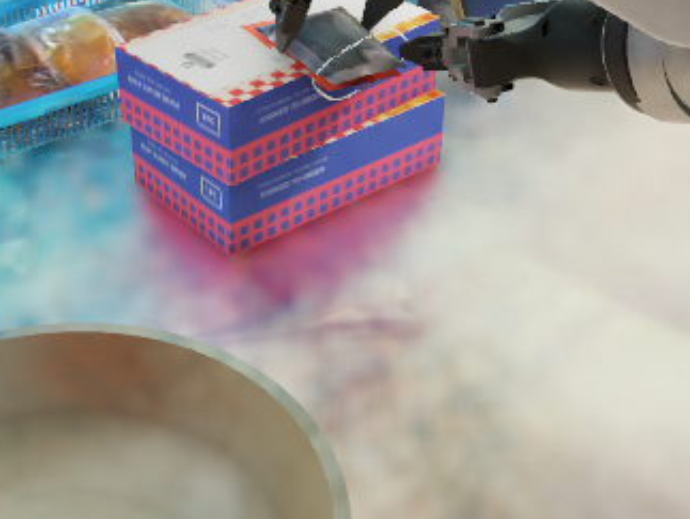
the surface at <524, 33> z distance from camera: 57.6 centimetres.
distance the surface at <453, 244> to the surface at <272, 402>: 23.9 centimetres.
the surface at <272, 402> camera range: 51.8 centimetres.
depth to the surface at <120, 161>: 79.5 centimetres.
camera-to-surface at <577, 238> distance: 73.0 centimetres.
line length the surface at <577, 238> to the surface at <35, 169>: 36.6 centimetres.
